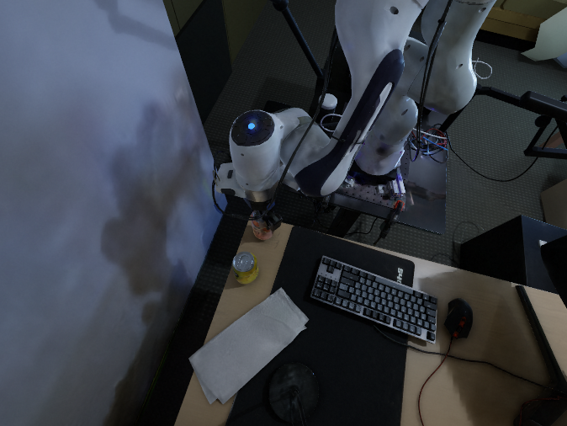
### Which has the larger distance to the camera, the white folded paper at (259, 327) or the surface at (243, 203)?
the surface at (243, 203)

### Which is closer: the yellow soda can at (246, 263), the surface at (140, 421)?
the yellow soda can at (246, 263)

### Determine the distance from the yellow soda can at (246, 263) to the black mouse at (461, 321). A rough figure will do.
62 cm

### The surface at (412, 81) and the black mouse at (461, 321): which of them is farther from the lens?
the black mouse at (461, 321)

### distance camera the surface at (290, 89)
A rough figure will do.
223 cm

### Answer this for the image: the surface at (195, 339) closer to the camera than the surface at (139, 114)? (Y/N)
N

### the depth at the surface at (86, 267)? A rough figure will do.
71 cm

### What's the length of the vector from the surface at (290, 89) to the white folded paper at (259, 327)? A rough figure will do.
204 cm

